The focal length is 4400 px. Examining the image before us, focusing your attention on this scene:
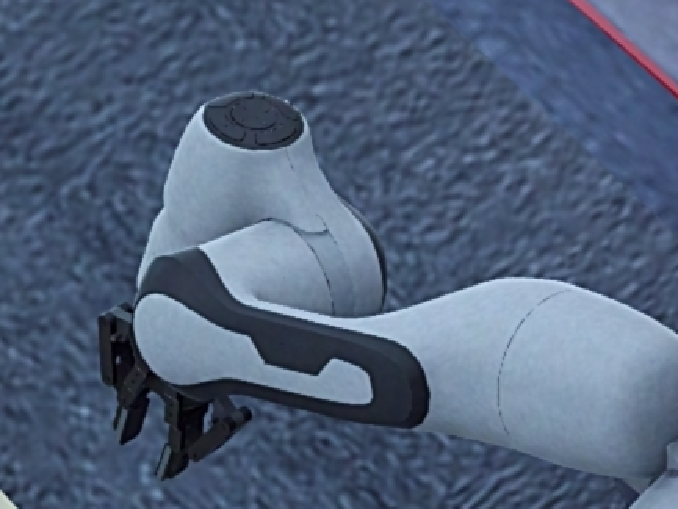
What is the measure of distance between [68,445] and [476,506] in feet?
1.34

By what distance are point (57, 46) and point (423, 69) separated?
385 millimetres

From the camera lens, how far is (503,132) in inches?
180.35

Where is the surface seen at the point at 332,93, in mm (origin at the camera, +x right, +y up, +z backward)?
(-7, 169, -4598)

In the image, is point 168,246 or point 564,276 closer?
point 168,246

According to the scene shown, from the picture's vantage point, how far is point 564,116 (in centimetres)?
459.5

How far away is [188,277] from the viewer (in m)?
2.88

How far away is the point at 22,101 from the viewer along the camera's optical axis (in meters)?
4.58

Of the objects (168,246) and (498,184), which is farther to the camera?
(498,184)

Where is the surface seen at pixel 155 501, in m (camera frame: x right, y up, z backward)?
(-0.180, -0.243, -4.326)

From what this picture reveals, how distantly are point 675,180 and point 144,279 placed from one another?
171.6 cm

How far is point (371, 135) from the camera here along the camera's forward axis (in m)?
4.57

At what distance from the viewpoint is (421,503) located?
433.8cm

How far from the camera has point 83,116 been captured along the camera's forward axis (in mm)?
4568

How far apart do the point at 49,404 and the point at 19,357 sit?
6.2 centimetres

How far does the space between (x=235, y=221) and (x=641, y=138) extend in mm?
1665

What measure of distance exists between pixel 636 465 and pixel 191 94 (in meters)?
1.94

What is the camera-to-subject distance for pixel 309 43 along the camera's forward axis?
4631 mm

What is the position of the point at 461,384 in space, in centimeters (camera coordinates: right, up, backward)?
(7.7, -8.2, -276.4)

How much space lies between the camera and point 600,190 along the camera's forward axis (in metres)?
4.55
